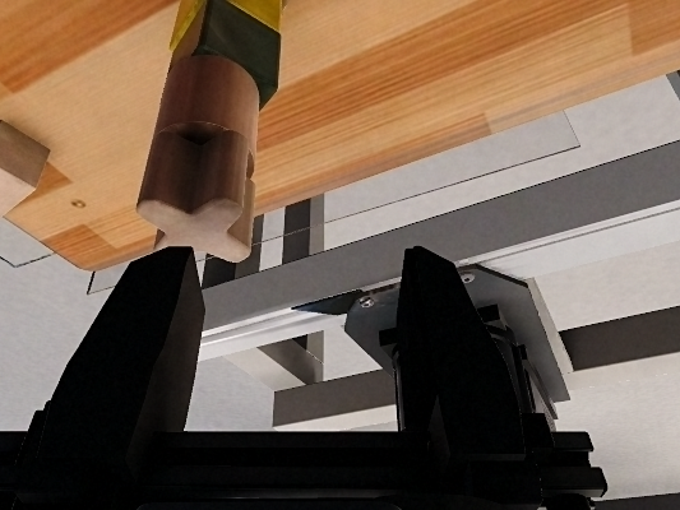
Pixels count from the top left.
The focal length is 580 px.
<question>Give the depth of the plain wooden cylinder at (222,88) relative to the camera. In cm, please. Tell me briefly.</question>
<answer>Somewhere near 15.7 centimetres.</answer>
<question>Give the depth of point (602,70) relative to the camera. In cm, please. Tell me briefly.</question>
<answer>Somewhere near 27.5 centimetres.</answer>
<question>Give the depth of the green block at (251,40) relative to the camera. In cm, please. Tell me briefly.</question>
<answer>Somewhere near 17.8 centimetres.</answer>
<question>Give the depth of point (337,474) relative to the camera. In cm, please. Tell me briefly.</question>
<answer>Somewhere near 9.1 centimetres.</answer>
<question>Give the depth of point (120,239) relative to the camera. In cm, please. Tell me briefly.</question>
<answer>Somewhere near 36.9 centimetres.</answer>
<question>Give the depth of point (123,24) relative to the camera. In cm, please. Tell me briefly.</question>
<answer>Somewhere near 24.8 centimetres.</answer>
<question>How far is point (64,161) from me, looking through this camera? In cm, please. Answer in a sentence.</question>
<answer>It's 31.2 centimetres away.</answer>
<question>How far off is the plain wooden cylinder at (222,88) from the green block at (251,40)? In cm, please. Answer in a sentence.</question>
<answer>They're about 3.0 centimetres apart.</answer>
